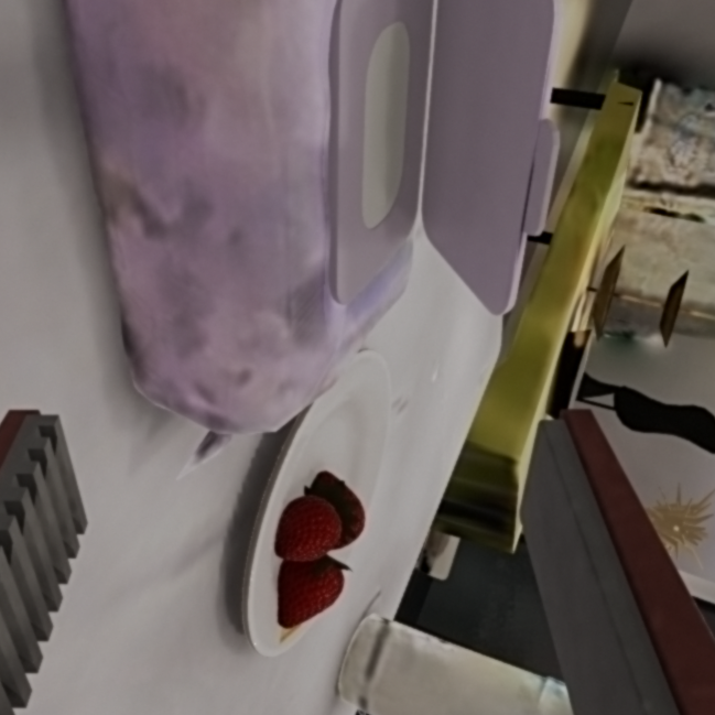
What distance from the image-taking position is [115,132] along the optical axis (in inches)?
6.58

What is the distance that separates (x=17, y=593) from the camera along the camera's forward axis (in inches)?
3.14

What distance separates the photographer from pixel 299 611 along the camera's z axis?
0.35 m

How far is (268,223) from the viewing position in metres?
0.17

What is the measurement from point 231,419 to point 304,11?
4.25 inches

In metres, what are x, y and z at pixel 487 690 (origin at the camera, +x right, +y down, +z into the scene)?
(0.088, 0.227, 0.527)

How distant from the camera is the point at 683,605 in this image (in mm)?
74

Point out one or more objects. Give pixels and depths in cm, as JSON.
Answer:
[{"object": "strawberry", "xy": [316, 528], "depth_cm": 33.8}]

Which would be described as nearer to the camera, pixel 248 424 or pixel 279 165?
pixel 279 165

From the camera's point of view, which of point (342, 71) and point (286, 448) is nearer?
point (342, 71)

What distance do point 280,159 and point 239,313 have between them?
43 millimetres

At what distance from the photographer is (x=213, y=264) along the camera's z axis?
0.588ft

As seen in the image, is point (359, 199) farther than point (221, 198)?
Yes

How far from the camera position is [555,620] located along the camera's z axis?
3.53 inches

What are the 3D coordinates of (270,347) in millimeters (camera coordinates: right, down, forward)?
(-23, -3, 192)

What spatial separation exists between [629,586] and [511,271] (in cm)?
12.3

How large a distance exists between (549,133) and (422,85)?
0.205 feet

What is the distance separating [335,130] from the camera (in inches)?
6.76
